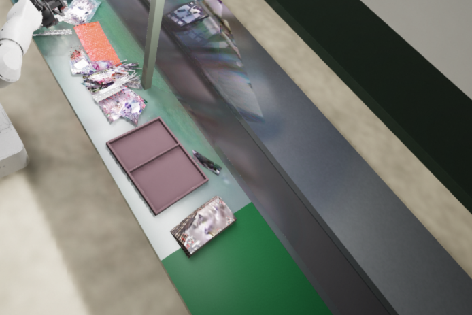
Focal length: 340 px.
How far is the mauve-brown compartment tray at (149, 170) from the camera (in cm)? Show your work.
Actual size ≈ 29.5 cm
Edge pixels: (130, 180), (182, 144)
Size in the image = √((182 − 130)² + (180 − 144)²) = 63 px
Depth = focal length × actual size ÷ size in the image = 340 × 29.5 ÷ 63 = 159.2 cm
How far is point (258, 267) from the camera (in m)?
1.425
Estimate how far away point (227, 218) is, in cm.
147.2
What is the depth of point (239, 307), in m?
1.321
